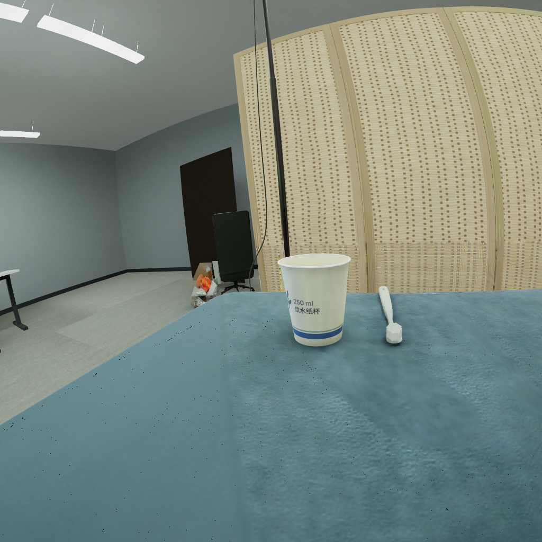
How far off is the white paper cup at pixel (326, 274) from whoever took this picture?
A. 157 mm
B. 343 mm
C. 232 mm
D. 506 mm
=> C.
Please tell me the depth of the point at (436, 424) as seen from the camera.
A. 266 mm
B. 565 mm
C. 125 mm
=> C.
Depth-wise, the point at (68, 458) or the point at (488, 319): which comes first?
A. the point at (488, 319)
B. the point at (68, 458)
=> B.
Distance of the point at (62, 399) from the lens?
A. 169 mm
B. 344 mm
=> A.
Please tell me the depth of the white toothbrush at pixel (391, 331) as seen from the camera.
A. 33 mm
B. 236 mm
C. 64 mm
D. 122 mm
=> B.
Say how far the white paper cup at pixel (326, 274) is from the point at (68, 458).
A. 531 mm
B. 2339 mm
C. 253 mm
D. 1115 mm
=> C.
